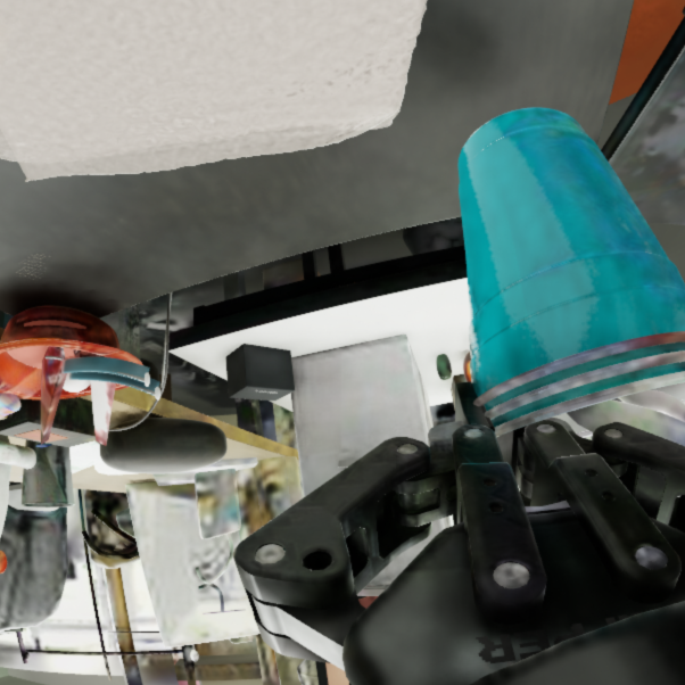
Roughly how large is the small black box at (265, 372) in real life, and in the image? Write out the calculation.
True span ≈ 11.3 cm
Opposite edges: (226, 372), (293, 372)
Apparent span = 293 - 226 = 67 px
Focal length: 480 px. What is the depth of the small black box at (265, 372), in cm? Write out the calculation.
Depth = focal length × true span / apparent span = 480 × 11.3 / 67 = 81.0 cm
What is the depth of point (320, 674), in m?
0.789
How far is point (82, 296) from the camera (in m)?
0.341
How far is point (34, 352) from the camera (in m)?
0.350
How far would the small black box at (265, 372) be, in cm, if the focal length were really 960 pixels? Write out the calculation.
Depth = focal length × true span / apparent span = 960 × 11.3 / 67 = 161.9 cm
